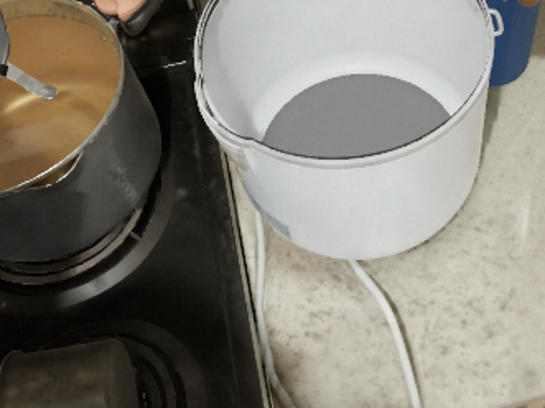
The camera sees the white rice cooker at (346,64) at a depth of 903 mm.
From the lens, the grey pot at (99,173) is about 722 mm away.
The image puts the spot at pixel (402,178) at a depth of 642 mm.
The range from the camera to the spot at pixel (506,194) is 800 mm.
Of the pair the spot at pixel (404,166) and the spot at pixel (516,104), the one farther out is the spot at pixel (516,104).
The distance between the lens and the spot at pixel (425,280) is 773 mm.
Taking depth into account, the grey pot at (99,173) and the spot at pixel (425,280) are 325 mm apart.
